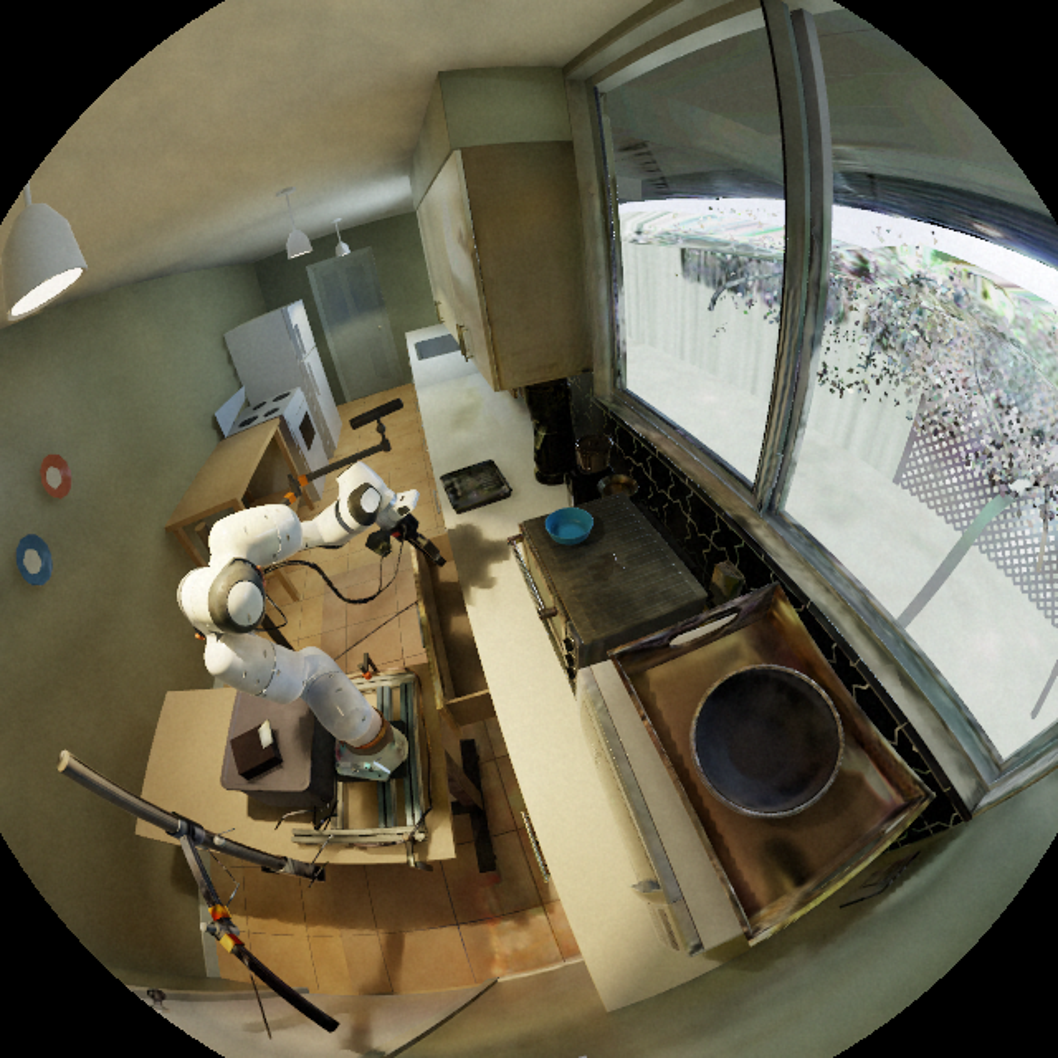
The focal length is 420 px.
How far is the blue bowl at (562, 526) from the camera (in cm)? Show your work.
Actual size ≈ 11.5 cm
Edge pixels: (545, 526), (591, 526)
Size in the image = 591 - 545 = 46 px
Depth = focal length * actual size / size in the image = 420 * 11.5 / 46 = 105.0 cm
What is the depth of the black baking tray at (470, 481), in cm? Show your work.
Actual size ≈ 24.7 cm
Edge pixels: (447, 495), (503, 477)
Size in the image = sqrt((503 - 447)^2 + (495 - 477)^2) = 59 px
Depth = focal length * actual size / size in the image = 420 * 24.7 / 59 = 175.8 cm
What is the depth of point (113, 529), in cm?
145.0
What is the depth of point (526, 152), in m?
0.885
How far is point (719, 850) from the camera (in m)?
0.421
